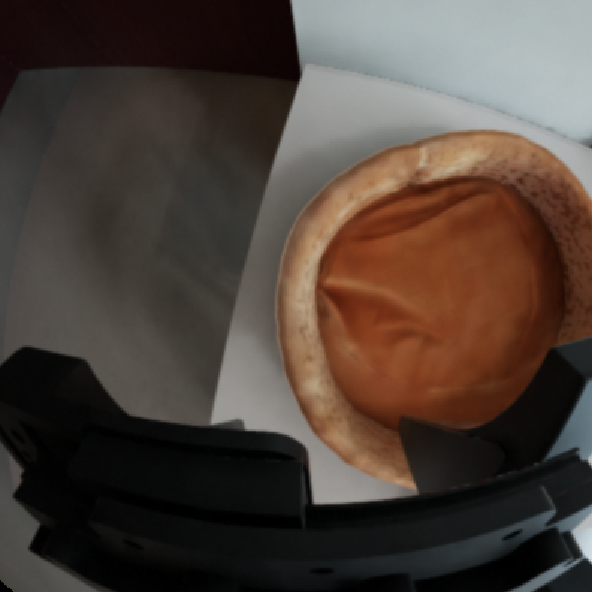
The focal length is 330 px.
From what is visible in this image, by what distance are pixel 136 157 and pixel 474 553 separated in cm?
130.2

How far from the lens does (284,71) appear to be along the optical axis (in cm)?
92.2

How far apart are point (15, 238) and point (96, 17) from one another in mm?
1008

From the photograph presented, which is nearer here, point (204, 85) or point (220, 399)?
point (220, 399)

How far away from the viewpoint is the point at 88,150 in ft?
3.55

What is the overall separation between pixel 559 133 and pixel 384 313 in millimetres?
239

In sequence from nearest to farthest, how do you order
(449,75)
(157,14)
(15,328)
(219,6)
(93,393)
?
1. (93,393)
2. (449,75)
3. (219,6)
4. (157,14)
5. (15,328)

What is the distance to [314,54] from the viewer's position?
0.22 meters

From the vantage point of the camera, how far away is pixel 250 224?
101.0cm

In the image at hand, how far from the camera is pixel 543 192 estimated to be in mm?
176

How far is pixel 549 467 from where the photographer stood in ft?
0.11

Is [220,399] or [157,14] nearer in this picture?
[220,399]

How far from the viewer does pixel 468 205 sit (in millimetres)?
210

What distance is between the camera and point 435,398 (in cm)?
22.2

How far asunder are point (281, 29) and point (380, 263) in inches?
33.96

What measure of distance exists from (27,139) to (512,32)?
1863 millimetres

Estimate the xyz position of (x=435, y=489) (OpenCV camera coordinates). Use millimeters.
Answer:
(47, 72, 100)

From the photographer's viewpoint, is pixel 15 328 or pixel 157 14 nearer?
pixel 157 14

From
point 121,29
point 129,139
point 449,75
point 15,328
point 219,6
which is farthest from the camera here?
point 15,328

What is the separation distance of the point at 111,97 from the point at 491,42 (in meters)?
1.45

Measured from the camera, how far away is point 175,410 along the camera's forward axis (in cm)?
106.3

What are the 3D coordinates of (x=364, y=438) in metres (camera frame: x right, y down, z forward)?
(0.036, 0.083, 0.177)

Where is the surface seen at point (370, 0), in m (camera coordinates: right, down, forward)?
(0.044, -0.184, 0.146)
